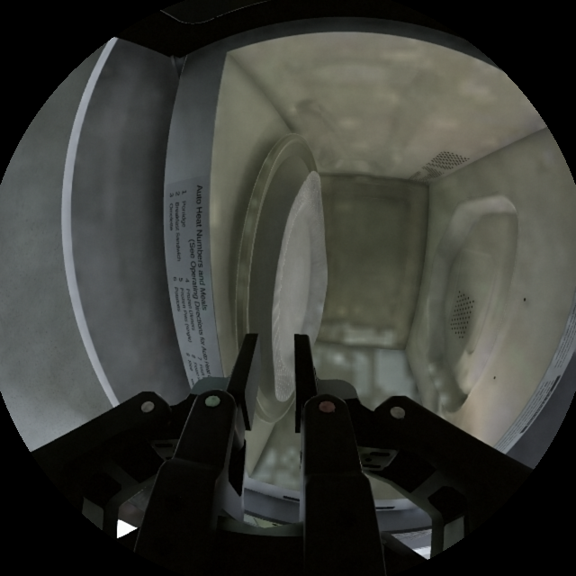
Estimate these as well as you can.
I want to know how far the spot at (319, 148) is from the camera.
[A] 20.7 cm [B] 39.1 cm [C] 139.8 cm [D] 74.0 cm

A

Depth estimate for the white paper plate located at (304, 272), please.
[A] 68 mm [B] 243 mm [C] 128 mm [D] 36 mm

B

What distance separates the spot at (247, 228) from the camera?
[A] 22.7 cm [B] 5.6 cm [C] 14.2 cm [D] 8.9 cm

D

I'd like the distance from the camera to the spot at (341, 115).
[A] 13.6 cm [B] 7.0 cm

A

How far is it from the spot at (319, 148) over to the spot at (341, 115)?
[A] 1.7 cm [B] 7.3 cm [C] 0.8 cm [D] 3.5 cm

B

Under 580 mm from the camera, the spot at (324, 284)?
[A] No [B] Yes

B

